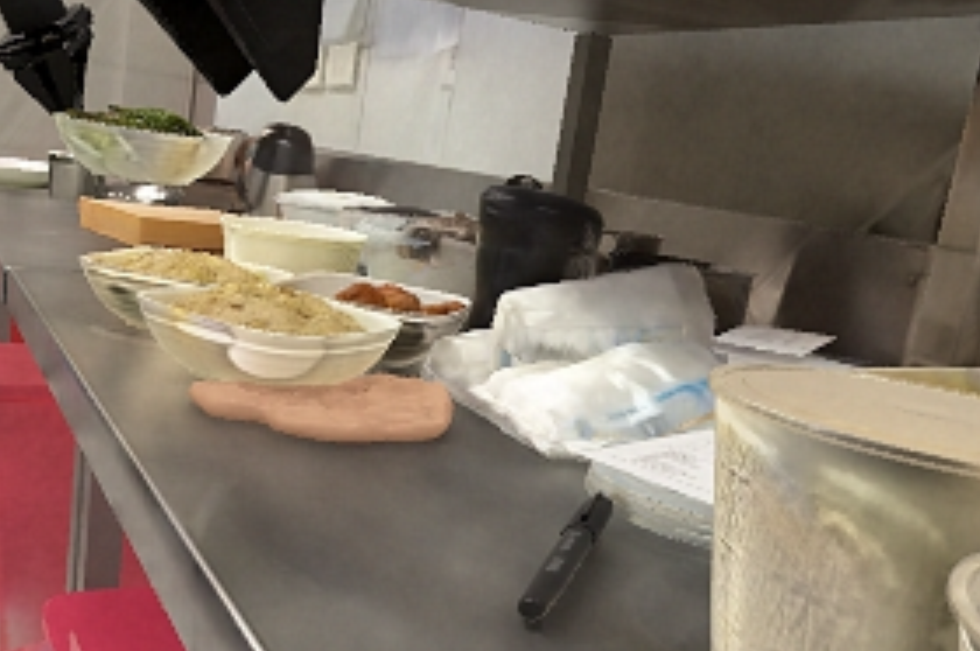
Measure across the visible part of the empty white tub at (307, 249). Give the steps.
Actual size ≈ 12.3 cm
Endpoints: (224, 240), (359, 255)
Size in the image = √((359 − 224)² + (255 − 240)²) = 136 px
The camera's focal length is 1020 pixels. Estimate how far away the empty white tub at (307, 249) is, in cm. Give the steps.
Depth = focal length × actual size / size in the image = 1020 × 12.3 / 136 = 92.2 cm
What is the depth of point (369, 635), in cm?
36.0
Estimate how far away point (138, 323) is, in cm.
81.5
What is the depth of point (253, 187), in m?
1.664
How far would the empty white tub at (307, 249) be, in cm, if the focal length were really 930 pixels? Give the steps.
Depth = focal length × actual size / size in the image = 930 × 12.3 / 136 = 84.1 cm
